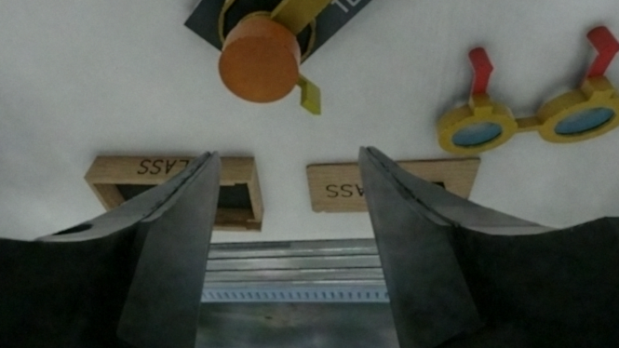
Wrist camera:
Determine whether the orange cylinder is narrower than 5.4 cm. yes
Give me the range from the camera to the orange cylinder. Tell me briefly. Maybe 15.4 cm.
